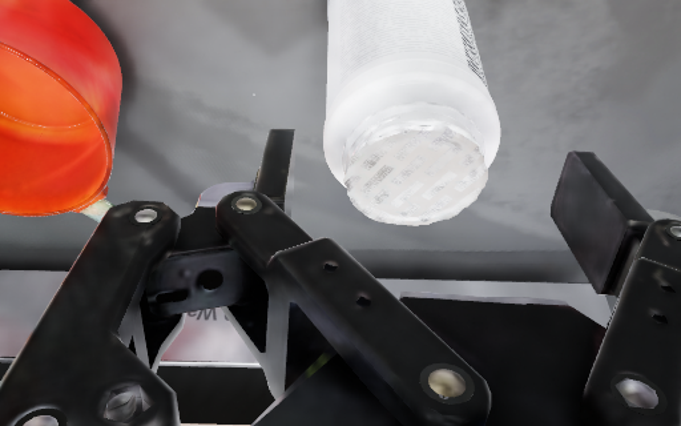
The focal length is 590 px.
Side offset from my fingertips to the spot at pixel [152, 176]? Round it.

left: 12 cm

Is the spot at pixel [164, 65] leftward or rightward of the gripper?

left

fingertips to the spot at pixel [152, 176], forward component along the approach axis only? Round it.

12 cm

